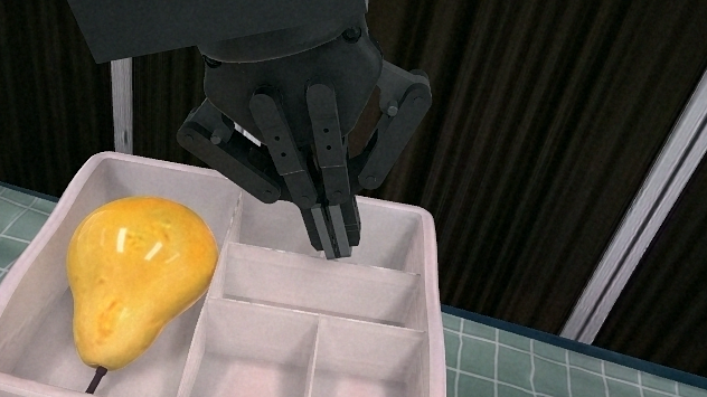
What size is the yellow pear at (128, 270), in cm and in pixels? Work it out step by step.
Real size ~ 8.0 cm
Edge pixels: (72, 326), (191, 210)
Size in pixels = sqrt((191 - 72)**2 + (326 - 210)**2) = 166 px
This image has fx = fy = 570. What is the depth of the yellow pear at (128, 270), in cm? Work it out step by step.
Depth = focal length * real size / size in pixels = 570 * 8.0 / 166 = 27.5 cm
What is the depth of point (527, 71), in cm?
63.9
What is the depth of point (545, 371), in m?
0.60
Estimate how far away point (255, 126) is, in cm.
27.1
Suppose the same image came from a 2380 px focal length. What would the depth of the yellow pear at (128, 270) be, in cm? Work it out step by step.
Depth = focal length * real size / size in pixels = 2380 * 8.0 / 166 = 114.7 cm
